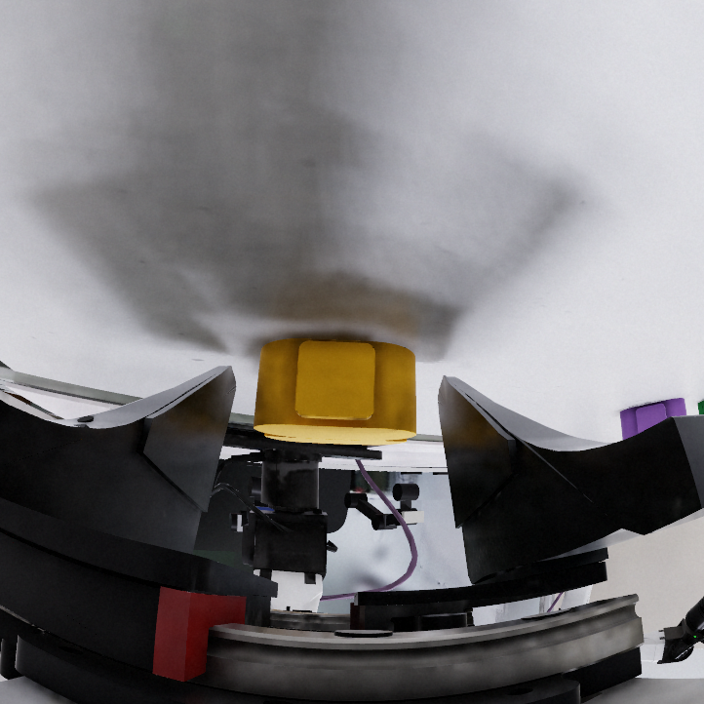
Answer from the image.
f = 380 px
The spot at column 165, row 296 has a depth from the camera of 10.9 cm.
The spot at column 315, row 369 has a depth from the camera of 12.9 cm.
The oval yellow toy brick at column 381, row 404 has a depth from the camera of 13.1 cm.
The spot at column 641, row 295 has a depth from the camera of 9.4 cm.
The spot at column 564, row 364 has a depth from the camera of 15.8 cm.
The spot at column 694, row 410 has a depth from the camera of 29.9 cm.
The spot at column 400, row 326 sits 12.6 cm from the camera.
Measured in 3D, the distance from the spot at column 315, row 369 to the oval yellow toy brick at column 381, row 404 is 2.6 cm.
